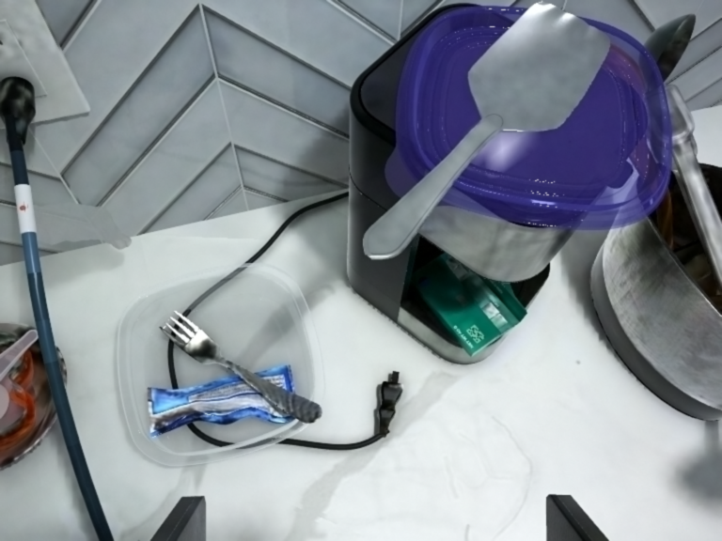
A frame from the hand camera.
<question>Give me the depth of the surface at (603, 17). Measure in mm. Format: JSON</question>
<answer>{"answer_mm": 574}</answer>
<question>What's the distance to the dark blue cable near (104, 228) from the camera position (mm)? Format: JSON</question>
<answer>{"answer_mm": 547}</answer>
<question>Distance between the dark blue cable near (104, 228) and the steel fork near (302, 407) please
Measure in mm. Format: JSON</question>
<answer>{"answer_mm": 226}</answer>
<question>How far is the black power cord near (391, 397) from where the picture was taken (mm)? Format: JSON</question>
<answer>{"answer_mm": 564}</answer>
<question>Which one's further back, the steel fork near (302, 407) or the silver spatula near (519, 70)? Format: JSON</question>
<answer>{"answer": "steel fork"}</answer>
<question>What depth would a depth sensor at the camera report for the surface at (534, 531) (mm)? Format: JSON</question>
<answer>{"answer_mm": 531}</answer>
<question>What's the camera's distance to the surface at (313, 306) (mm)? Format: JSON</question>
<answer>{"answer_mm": 622}</answer>
